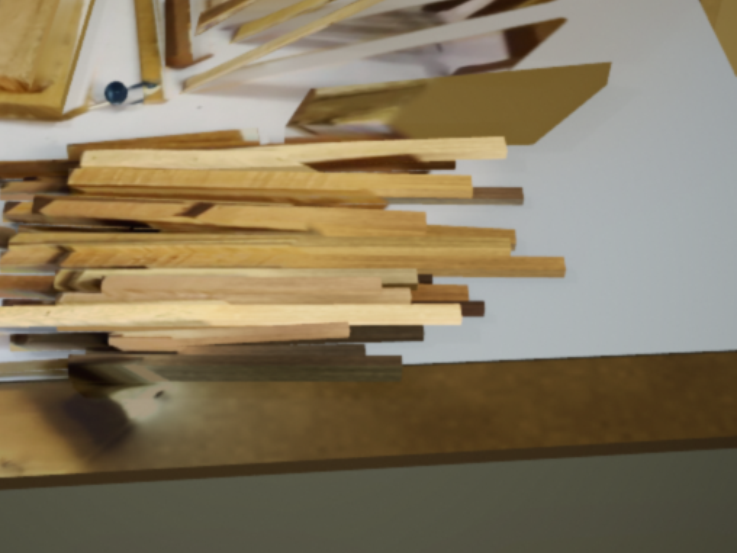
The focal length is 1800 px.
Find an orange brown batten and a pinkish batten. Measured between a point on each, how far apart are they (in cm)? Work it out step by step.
Orange brown batten: pixel (273, 218), depth ≈ 173.4 cm
Pinkish batten: pixel (335, 299), depth ≈ 167.4 cm
Difference across the image ≈ 9.7 cm
Depth difference = 173.4 - 167.4 = 6.0 cm
Total distance = √(difference across the image² + depth difference²) = √(9.7² + 6.0²) = 11.4 cm
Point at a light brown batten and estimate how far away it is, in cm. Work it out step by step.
Location: (285, 182)
Edge pixels: (68, 179), (472, 186)
Apparent span = √((472 - 68)² + (186 - 179)²) = 404 px
True span ≈ 39.9 cm
Depth = focal length × true span / apparent span = 1800 × 39.9 / 404 = 177.8 cm
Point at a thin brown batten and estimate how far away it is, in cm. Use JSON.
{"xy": [55, 366], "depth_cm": 162.8}
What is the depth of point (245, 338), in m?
1.64
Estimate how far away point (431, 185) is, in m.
1.78
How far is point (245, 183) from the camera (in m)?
1.78
